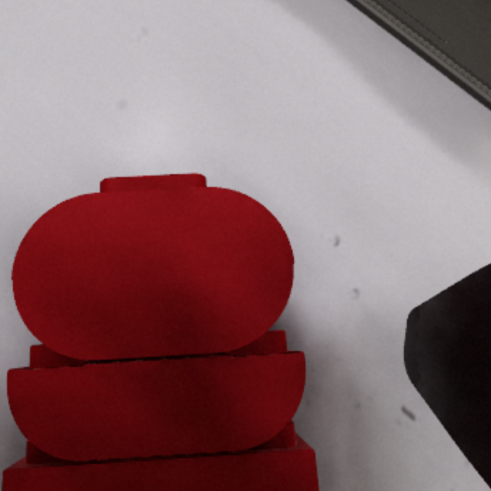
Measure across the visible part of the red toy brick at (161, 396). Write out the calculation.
True size ≈ 6.2 cm
Opposite edges: (10, 406), (303, 388)
Apparent size = sqrt((303 - 10)^2 + (406 - 388)^2) = 294 px
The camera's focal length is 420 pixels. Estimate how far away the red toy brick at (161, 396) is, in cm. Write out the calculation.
Distance = focal length * true size / apparent size = 420 * 6.2 / 294 = 8.9 cm
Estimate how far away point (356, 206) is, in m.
0.132
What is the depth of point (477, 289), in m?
0.059
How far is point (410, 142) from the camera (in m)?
0.138
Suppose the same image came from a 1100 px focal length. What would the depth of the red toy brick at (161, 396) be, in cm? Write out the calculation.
Distance = focal length * true size / apparent size = 1100 * 6.2 / 294 = 23.2 cm
